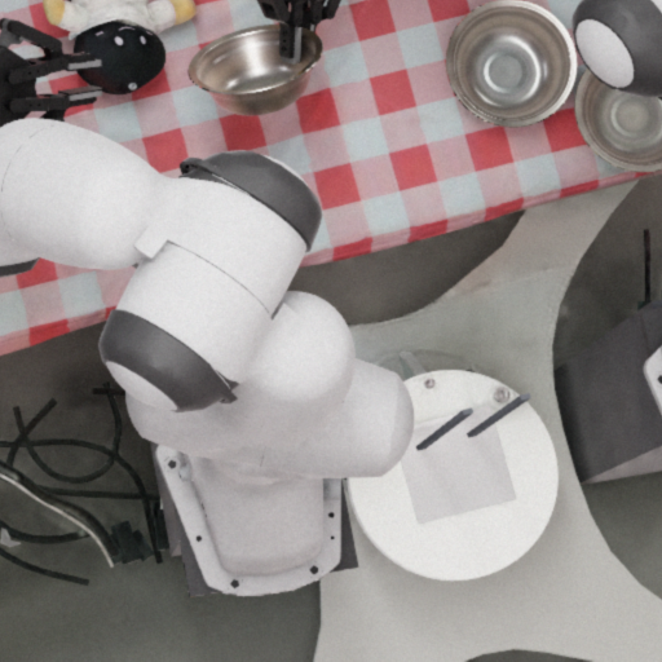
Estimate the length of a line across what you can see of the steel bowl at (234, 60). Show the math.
Physical size ≈ 12.4 cm
Opposite edges: (196, 86), (321, 54)
Apparent size = √((321 - 196)² + (86 - 54)²) = 129 px
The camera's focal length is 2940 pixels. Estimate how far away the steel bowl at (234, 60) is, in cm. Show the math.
Distance = focal length · physical size / apparent size = 2940 · 12.4 / 129 = 282.6 cm
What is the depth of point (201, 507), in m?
2.92
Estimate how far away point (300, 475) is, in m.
2.65
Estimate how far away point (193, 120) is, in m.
3.02
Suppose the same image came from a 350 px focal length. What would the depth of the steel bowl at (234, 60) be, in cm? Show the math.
Distance = focal length · physical size / apparent size = 350 · 12.4 / 129 = 33.6 cm
